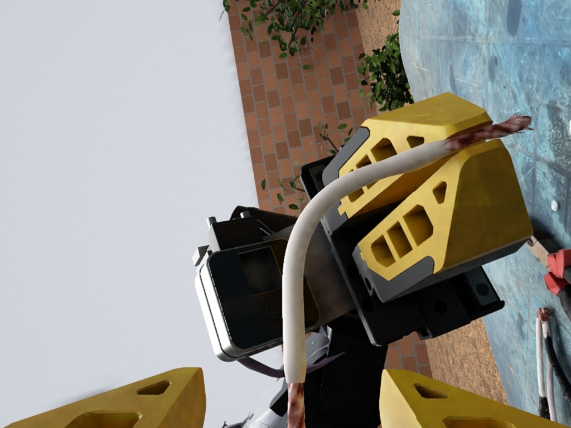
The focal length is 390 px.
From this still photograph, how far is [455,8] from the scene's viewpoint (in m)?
0.433

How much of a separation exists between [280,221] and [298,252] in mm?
167

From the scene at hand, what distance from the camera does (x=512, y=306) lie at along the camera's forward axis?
16.94 inches

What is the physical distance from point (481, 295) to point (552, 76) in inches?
7.98

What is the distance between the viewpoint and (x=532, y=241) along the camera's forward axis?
1.084 ft

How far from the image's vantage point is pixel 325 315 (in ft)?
0.618

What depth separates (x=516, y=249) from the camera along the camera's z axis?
150 millimetres

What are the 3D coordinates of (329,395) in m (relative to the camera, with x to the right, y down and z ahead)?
(0.028, 0.114, 0.245)

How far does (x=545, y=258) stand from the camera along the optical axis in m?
0.316

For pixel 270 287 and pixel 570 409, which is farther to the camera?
pixel 570 409

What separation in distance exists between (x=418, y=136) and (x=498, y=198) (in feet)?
0.100

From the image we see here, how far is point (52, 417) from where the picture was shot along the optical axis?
0.219ft

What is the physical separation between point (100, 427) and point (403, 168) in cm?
9.2

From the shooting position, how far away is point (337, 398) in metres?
0.244

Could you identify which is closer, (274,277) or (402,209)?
(402,209)

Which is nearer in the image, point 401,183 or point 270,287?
point 401,183

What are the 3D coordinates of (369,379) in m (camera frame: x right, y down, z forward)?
(0.052, 0.102, 0.242)
